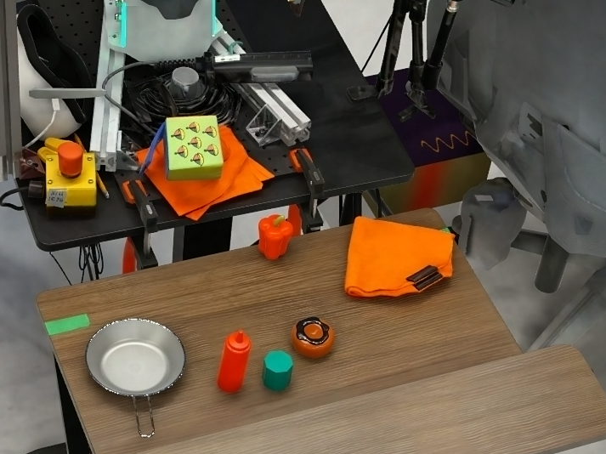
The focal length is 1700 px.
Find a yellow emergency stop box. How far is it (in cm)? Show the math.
Pixel: (70, 195)
Edges: (70, 142), (70, 215)
Apparent size = 215 - 142 = 73 px
Physical size ≈ 11.2 cm
Depth = focal length × physical size / apparent size = 1700 × 11.2 / 73 = 260.8 cm
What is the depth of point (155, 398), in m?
2.295
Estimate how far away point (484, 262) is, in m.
3.344
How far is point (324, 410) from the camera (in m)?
2.141
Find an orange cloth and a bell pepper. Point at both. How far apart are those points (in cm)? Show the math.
Orange cloth: at (377, 246), depth ≈ 249.5 cm
Bell pepper: at (269, 245), depth ≈ 245.2 cm
Gap in the image plane ≈ 15.8 cm
Depth gap = 249.5 - 245.2 = 4.3 cm
Distance = √(gap in the image plane² + depth gap²) = √(15.8² + 4.3²) = 16.4 cm
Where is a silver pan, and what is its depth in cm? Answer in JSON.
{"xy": [126, 366], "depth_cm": 232.6}
